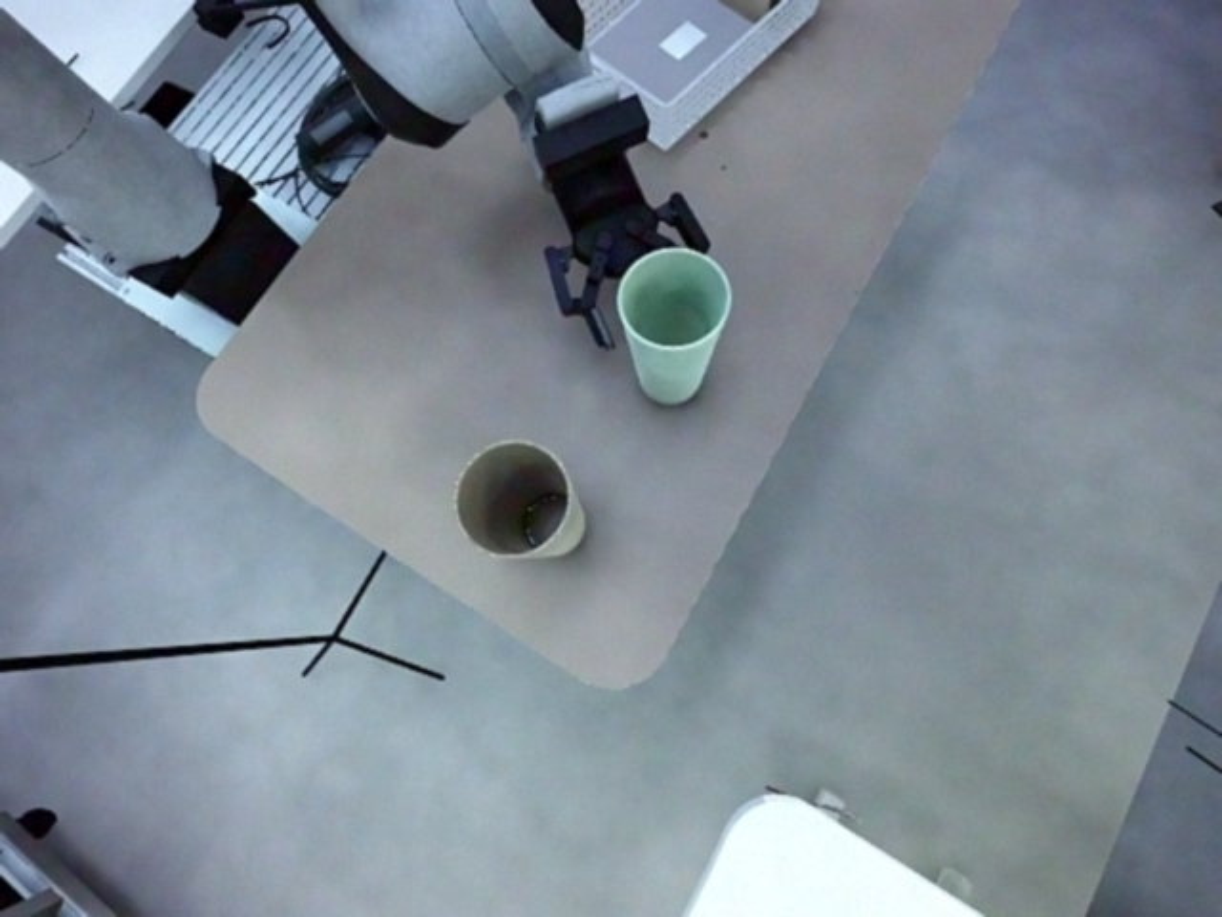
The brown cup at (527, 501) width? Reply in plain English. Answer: The estimated width of the brown cup at (527, 501) is 92 mm.
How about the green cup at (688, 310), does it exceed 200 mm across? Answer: no
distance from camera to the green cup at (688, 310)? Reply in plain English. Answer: Measured from the camera, the green cup at (688, 310) is 509 mm away.
